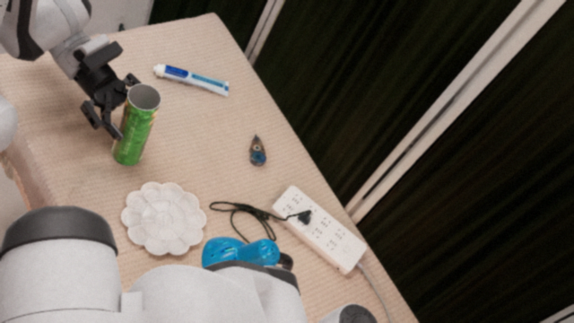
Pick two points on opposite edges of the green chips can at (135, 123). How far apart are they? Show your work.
Physical span ≈ 6.6 cm
Edge pixels: (120, 119), (151, 129)
Span in pixels = √((151 − 120)² + (129 − 119)²) = 33 px
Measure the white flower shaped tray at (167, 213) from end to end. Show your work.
Physical span ≈ 18.2 cm
Edge pixels: (127, 195), (200, 241)
Span in pixels = √((200 − 127)² + (241 − 195)²) = 86 px
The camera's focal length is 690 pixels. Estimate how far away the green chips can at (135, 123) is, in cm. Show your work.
Distance from the camera = focal length × physical span / span in pixels = 690 × 6.6 / 33 = 138.0 cm
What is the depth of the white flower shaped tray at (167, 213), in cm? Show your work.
Distance from the camera = focal length × physical span / span in pixels = 690 × 18.2 / 86 = 146.0 cm
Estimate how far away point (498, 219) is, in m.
1.541
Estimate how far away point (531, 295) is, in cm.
156.2
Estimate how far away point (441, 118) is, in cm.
153.1
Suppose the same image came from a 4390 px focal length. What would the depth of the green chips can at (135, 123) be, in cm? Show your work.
Distance from the camera = focal length × physical span / span in pixels = 4390 × 6.6 / 33 = 878.0 cm
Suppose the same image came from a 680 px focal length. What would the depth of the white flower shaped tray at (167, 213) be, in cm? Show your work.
Distance from the camera = focal length × physical span / span in pixels = 680 × 18.2 / 86 = 143.9 cm
